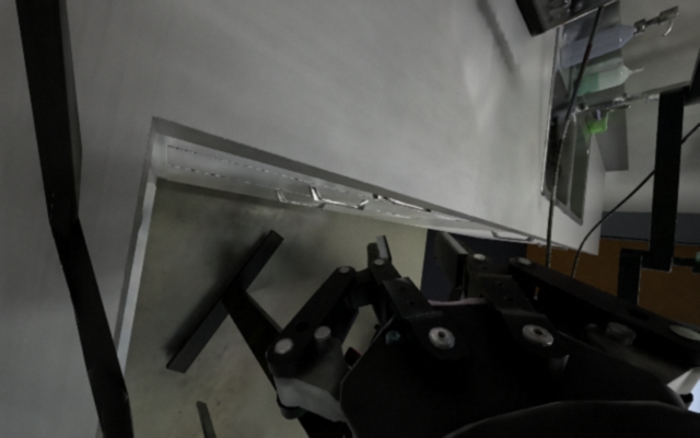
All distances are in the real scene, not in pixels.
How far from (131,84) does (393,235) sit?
63.29 inches

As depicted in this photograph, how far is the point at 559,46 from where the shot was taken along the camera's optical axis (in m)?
0.662

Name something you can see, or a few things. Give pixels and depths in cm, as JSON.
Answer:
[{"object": "translucent plastic bottle", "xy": [619, 38], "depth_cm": 57.9}]

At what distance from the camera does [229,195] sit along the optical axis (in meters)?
0.982

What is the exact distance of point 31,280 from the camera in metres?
0.103

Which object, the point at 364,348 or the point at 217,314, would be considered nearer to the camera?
the point at 217,314

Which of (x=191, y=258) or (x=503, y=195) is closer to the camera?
(x=503, y=195)

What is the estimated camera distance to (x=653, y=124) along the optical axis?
3.664 feet

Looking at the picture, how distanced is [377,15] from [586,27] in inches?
35.17

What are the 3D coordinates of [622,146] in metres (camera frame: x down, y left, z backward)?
(-0.419, -1.573, -1.323)

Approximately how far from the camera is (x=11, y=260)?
0.327 feet

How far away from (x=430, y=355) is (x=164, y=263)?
3.540 ft

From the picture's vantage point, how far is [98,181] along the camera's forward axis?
11.5cm

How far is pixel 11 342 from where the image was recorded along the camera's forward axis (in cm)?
10.1

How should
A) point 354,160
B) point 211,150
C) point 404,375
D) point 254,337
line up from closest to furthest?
point 404,375 < point 354,160 < point 211,150 < point 254,337

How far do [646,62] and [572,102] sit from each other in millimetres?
697

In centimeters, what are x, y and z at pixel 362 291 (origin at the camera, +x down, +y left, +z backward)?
(3.6, -0.6, -11.5)

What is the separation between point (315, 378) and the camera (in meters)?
0.070
